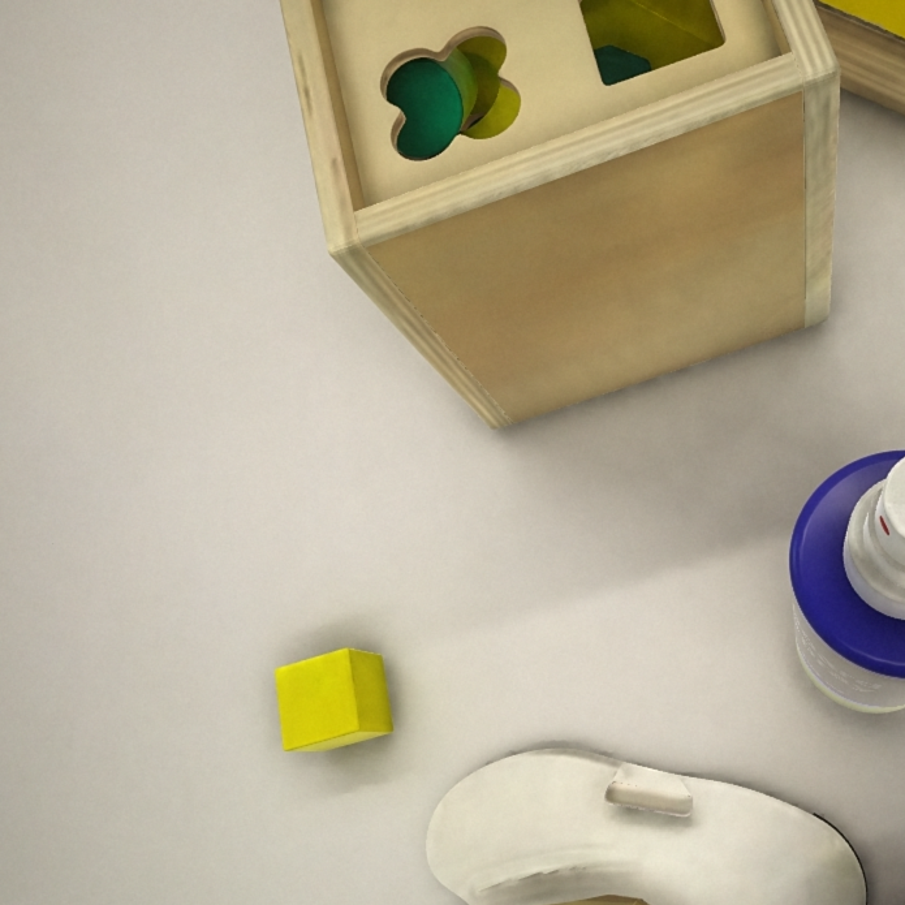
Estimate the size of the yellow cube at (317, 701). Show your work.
True size ≈ 4.0 cm
Opposite edges: (278, 708), (387, 691)
Apparent size = √((387 - 278)² + (708 - 691)²) = 110 px
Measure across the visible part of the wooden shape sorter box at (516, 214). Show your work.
True size ≈ 15.3 cm
Opposite edges: (320, 214), (834, 214)
Apparent size = 834 - 320 = 514 px
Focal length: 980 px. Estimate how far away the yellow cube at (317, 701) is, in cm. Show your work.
Distance = focal length · true size / apparent size = 980 · 4.0 / 110 = 35.6 cm
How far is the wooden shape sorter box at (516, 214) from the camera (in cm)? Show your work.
Distance = focal length · true size / apparent size = 980 · 15.3 / 514 = 29.2 cm
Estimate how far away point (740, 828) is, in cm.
33.0
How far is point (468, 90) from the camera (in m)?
0.326
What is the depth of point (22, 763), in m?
0.397
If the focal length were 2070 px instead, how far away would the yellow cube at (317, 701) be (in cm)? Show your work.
Distance = focal length · true size / apparent size = 2070 · 4.0 / 110 = 75.3 cm
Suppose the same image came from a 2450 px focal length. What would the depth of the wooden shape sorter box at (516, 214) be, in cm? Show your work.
Distance = focal length · true size / apparent size = 2450 · 15.3 / 514 = 72.9 cm
